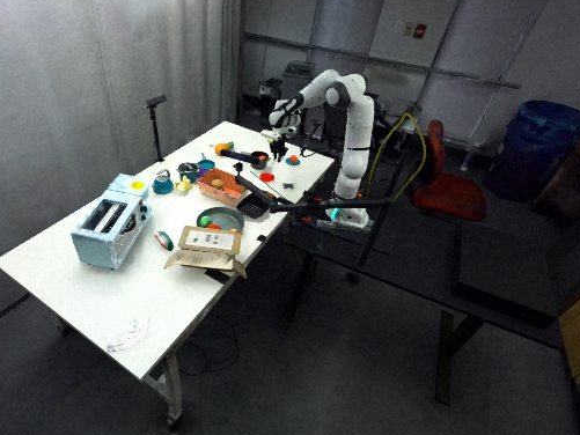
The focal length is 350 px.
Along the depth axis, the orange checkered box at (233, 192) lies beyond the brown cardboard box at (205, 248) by 0.52 metres.
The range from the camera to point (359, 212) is 1.86 metres.
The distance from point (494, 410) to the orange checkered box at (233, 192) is 1.89 metres.
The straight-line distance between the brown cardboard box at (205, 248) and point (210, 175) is 0.63 metres.
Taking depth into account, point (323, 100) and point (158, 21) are 1.54 metres apart.
